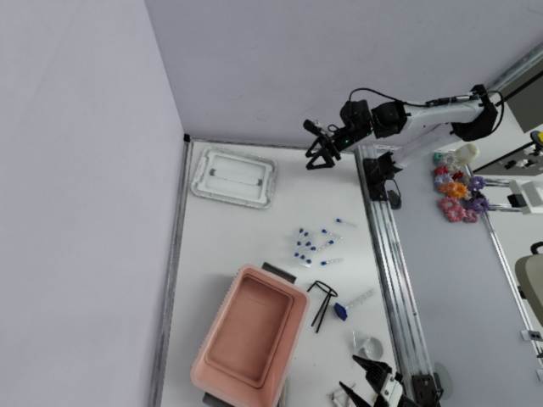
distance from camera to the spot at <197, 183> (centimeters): 80.9
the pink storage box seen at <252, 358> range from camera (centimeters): 63.6
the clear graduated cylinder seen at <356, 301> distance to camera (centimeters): 72.4
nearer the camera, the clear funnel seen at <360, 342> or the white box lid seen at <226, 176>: clear funnel
